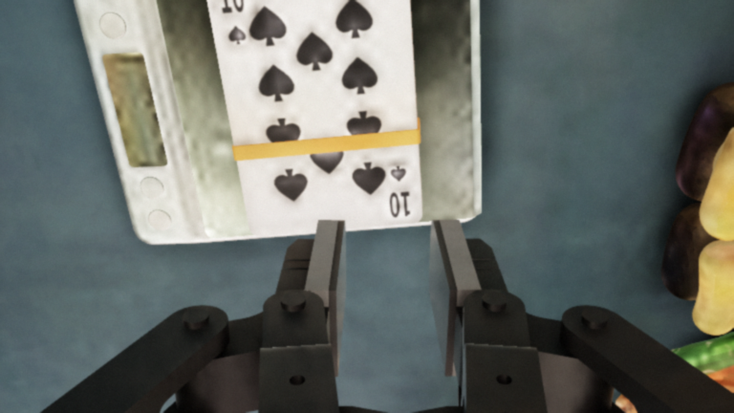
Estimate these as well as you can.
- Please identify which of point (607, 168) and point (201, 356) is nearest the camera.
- Point (201, 356) is closest.
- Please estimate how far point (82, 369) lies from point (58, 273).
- 4.8cm or so.
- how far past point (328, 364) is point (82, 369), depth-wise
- 19.3cm more distance.
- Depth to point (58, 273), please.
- Somewhere near 29.1cm.
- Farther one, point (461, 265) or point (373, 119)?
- Probably point (373, 119).
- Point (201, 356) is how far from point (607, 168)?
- 18.8cm
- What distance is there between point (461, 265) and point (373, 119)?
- ~7.7cm
